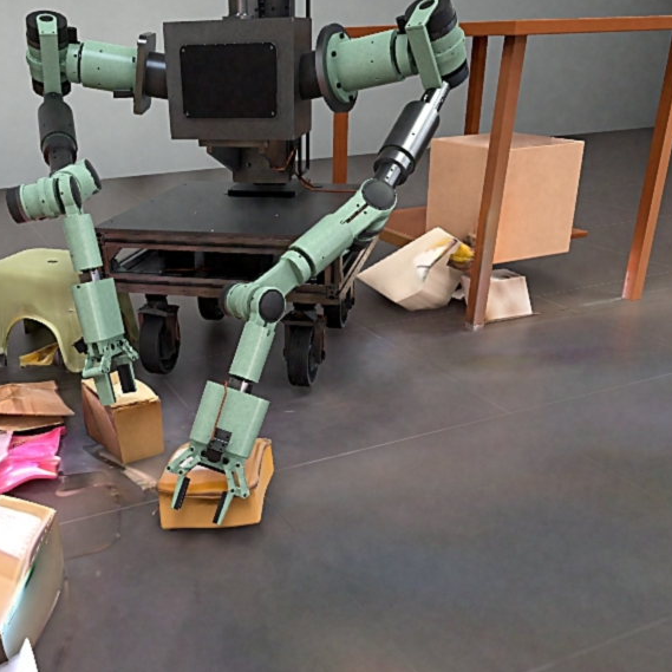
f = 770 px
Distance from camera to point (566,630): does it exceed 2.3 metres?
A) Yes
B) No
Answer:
B) No
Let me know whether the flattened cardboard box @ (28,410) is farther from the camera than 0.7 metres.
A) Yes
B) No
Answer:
A) Yes
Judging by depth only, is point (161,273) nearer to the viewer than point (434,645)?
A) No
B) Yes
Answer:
A) No
